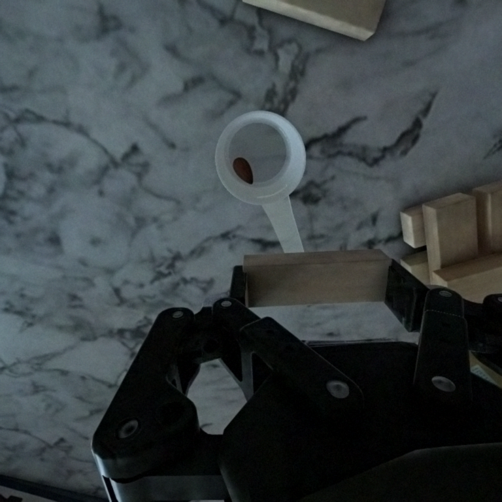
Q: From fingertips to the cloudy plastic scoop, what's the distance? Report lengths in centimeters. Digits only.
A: 7.6
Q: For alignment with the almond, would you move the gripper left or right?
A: left
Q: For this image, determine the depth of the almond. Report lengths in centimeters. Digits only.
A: 19.2
